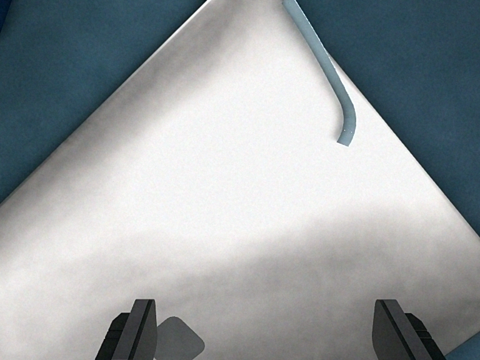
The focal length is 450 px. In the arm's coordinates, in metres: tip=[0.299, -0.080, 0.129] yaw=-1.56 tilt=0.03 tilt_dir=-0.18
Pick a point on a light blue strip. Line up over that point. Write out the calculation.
Light blue strip: at (314, 47)
Where the gripper would land: (259, 264)
Gap right in the picture ≈ 0.022 m
Gap up in the picture ≈ 0.103 m
Picture right, in the arm's axes = (cos(yaw), sin(yaw)) = (cos(-1.56), sin(-1.56)) = (0.011, -1.000)
Picture up, in the arm's axes = (-sin(yaw), cos(yaw)) = (1.000, 0.011)
Move = gap right * picture right + gap up * picture up = 0.022 * (0.011, -1.000) + 0.103 * (1.000, 0.011) = (0.103, -0.021) m
New position = tip + move = (0.299, -0.080) + (0.103, -0.021) = (0.402, -0.101) m
Distance to move = sqrt(0.103^2 + (-0.021)^2) = 0.105 m
Lined up before moving (within 0.02 m)? 0.105 >= 0.02, so no
